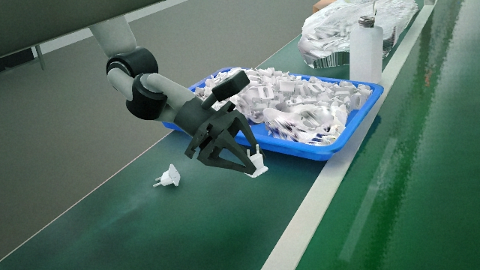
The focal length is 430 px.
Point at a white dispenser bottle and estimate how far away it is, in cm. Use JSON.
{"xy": [372, 55], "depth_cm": 103.0}
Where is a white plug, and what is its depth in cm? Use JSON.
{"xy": [254, 160], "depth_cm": 65.4}
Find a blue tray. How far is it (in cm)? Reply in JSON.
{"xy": [340, 141], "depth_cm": 76.9}
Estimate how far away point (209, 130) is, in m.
0.636
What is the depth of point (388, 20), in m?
1.434
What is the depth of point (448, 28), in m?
1.478
